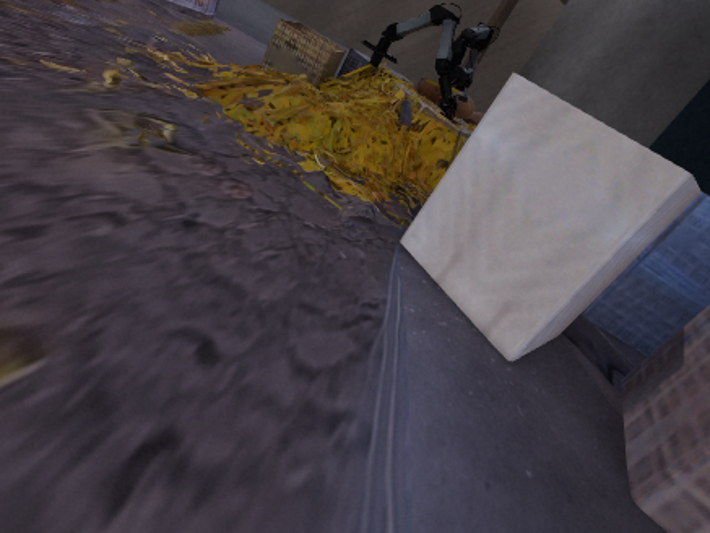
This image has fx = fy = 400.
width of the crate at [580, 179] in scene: 585 mm
